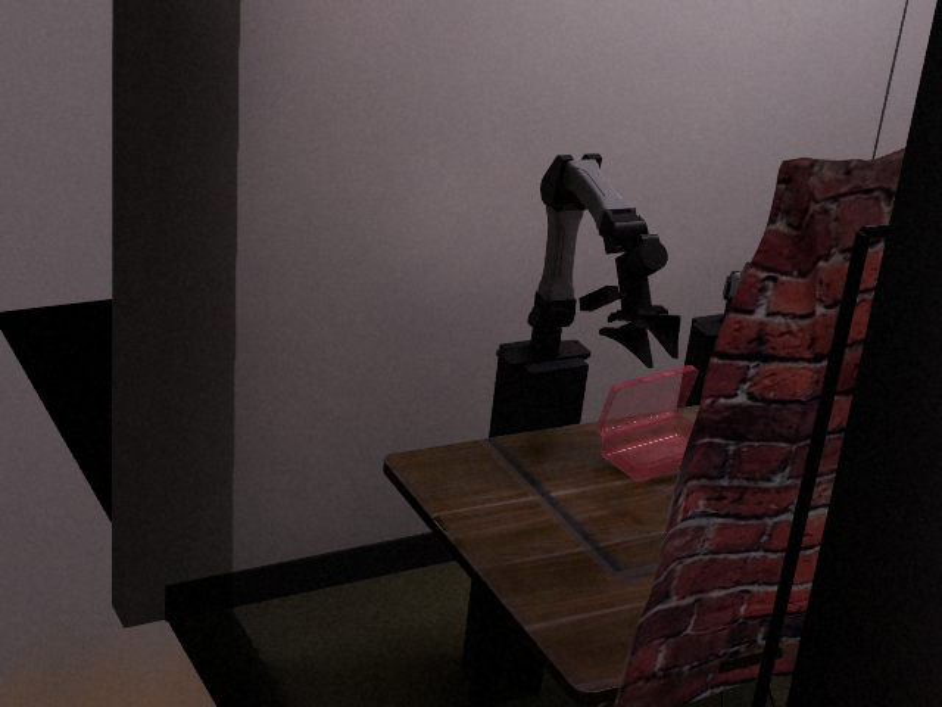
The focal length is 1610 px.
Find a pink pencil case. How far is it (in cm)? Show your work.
Pixel: (636, 441)
Endpoints: (641, 377), (665, 474)
Apparent size = √((665 − 641)² + (474 − 377)²) = 100 px
True size ≈ 18.6 cm
Depth = focal length × true size ÷ apparent size = 1610 × 18.6 ÷ 100 = 299.5 cm
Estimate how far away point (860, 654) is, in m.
1.78
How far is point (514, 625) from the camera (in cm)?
256.2
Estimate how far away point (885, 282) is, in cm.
165.1
